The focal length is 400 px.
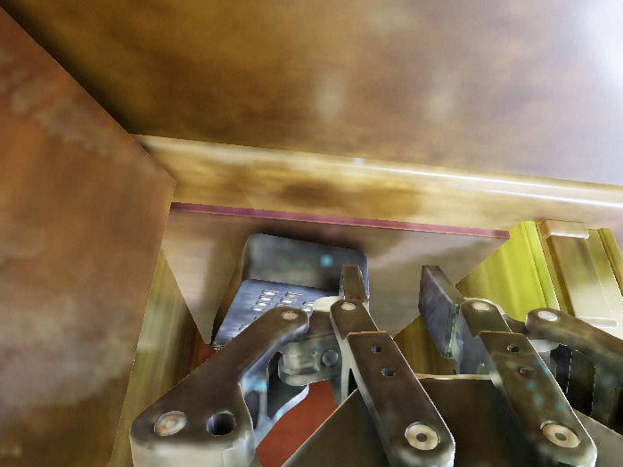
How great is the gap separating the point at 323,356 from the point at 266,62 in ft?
0.287

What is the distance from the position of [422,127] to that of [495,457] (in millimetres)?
98

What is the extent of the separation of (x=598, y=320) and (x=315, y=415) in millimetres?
259

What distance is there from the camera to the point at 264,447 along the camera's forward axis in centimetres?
33.4

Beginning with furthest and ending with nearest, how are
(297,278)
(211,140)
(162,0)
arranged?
(297,278), (211,140), (162,0)

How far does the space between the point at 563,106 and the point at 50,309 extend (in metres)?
0.157

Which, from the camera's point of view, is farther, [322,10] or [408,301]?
[408,301]

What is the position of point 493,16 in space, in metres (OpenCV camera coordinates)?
(0.046, -0.055, 0.099)

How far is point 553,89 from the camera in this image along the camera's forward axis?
0.118 m

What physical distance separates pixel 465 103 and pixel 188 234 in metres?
0.128

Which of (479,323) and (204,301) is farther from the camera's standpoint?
(204,301)

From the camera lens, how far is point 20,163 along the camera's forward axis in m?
0.096

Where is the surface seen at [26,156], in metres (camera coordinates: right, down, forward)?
(-0.068, -0.018, 0.097)

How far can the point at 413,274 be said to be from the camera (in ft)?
0.717

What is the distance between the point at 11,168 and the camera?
0.093 metres

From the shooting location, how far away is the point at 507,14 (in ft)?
0.324

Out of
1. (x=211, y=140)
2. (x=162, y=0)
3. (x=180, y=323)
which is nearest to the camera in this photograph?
(x=162, y=0)

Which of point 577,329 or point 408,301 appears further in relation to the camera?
point 408,301

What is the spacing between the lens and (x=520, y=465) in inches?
2.84

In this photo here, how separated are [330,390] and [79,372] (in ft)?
0.949

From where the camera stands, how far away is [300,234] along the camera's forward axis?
0.598ft

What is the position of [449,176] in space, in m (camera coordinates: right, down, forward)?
(0.053, -0.022, 0.152)

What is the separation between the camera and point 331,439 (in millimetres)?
78
